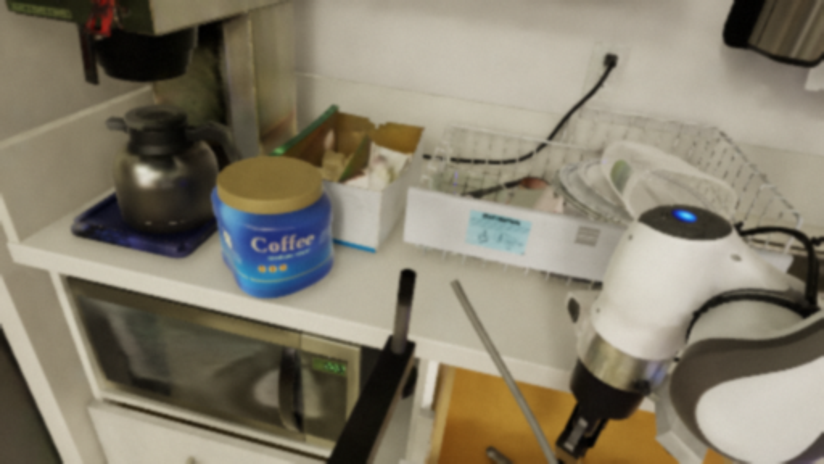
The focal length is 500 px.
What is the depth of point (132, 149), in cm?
76.9
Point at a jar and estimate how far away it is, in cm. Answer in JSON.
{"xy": [245, 245], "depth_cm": 67.7}
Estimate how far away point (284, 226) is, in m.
0.665
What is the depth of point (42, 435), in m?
1.004
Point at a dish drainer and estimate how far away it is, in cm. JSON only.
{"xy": [507, 242], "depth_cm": 78.7}
